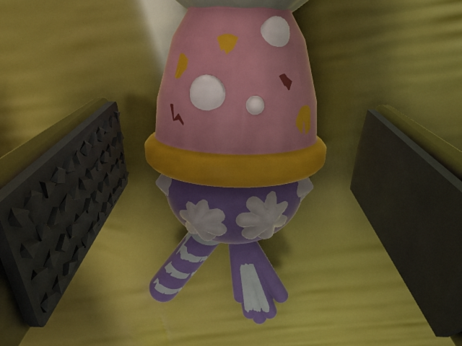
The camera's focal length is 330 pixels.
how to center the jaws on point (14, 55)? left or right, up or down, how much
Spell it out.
three inches left; one inch up
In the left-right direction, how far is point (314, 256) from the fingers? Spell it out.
one inch right
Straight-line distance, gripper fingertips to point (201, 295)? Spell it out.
three inches
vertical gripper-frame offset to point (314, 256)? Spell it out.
two inches down
